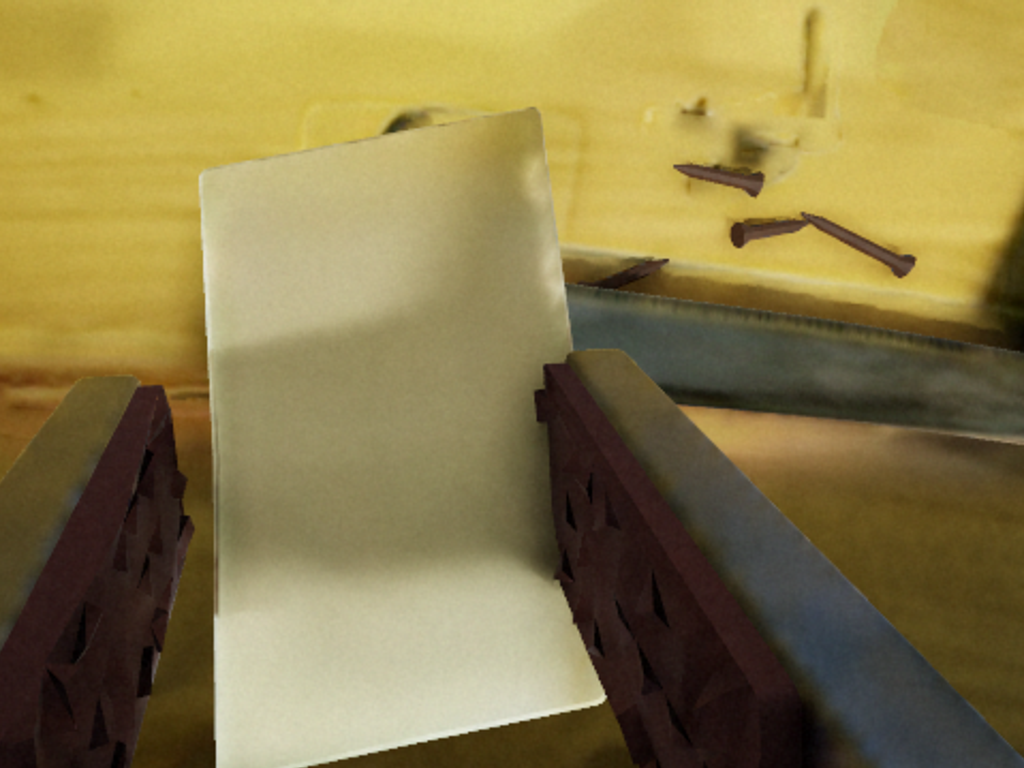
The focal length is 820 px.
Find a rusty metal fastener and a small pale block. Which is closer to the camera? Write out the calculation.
Rusty metal fastener: pixel (740, 234), depth ≈ 25.9 cm
Small pale block: pixel (351, 587), depth ≈ 6.8 cm
Depths: 6.8 < 25.9
Closer to the camera: small pale block
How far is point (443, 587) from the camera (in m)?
0.07
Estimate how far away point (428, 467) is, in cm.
7.0
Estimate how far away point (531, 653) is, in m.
0.07
